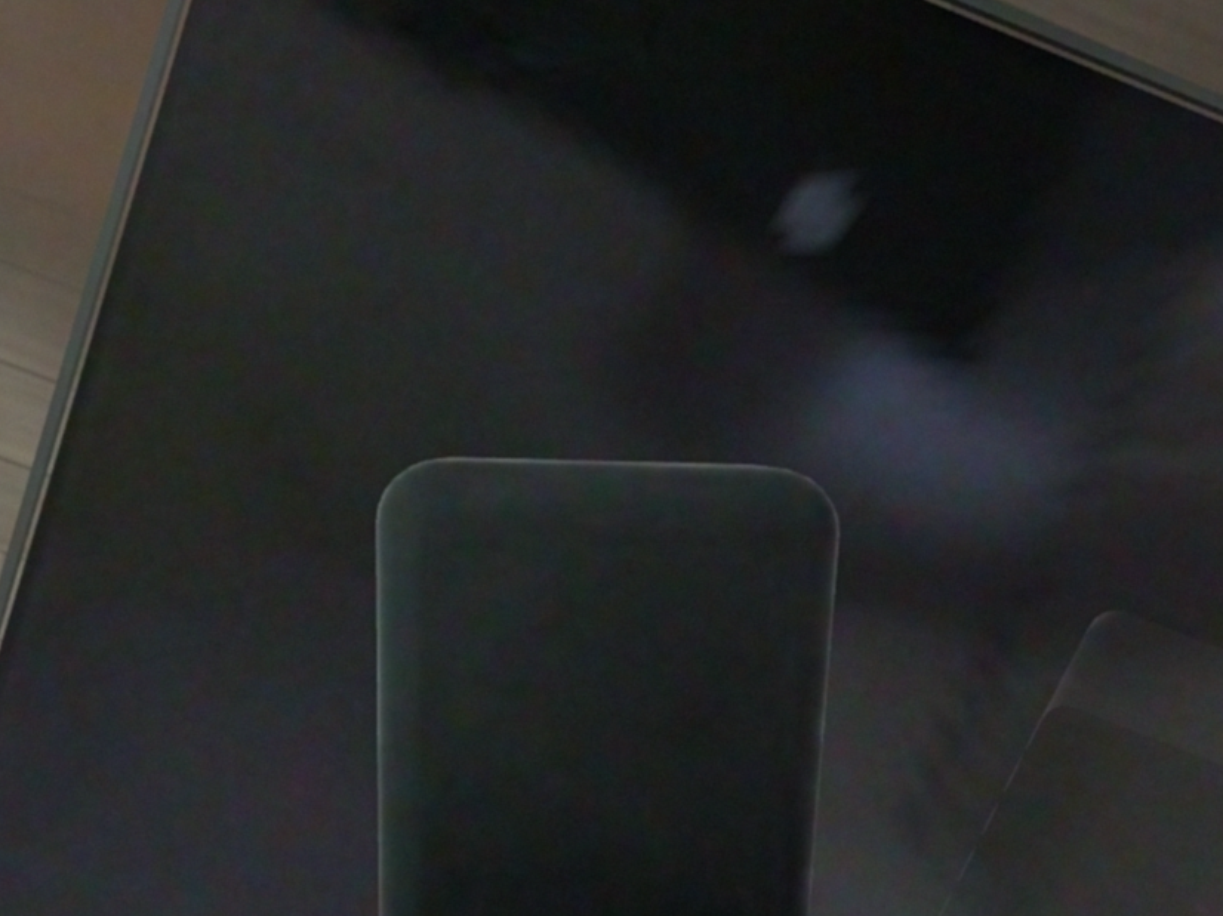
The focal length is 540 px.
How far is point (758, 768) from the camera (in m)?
0.07
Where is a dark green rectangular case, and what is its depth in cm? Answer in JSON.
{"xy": [622, 751], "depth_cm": 7.4}
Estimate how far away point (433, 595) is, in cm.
7.2
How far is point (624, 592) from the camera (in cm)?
7.2
